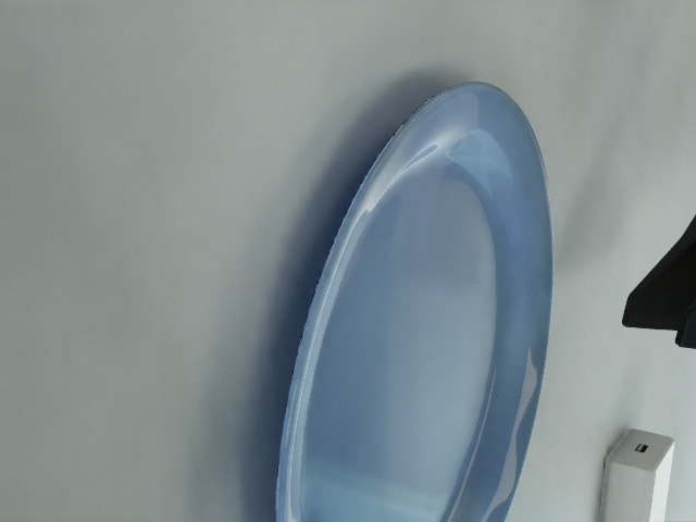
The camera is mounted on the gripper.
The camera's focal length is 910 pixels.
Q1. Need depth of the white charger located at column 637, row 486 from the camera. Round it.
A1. about 51 cm

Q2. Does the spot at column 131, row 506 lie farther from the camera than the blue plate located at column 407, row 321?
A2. no

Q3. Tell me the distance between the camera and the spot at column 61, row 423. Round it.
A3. about 15 cm

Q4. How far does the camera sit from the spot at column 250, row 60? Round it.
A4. about 18 cm

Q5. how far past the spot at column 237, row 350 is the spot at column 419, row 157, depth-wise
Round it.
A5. about 5 cm

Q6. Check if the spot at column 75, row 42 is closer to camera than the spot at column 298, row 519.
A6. yes

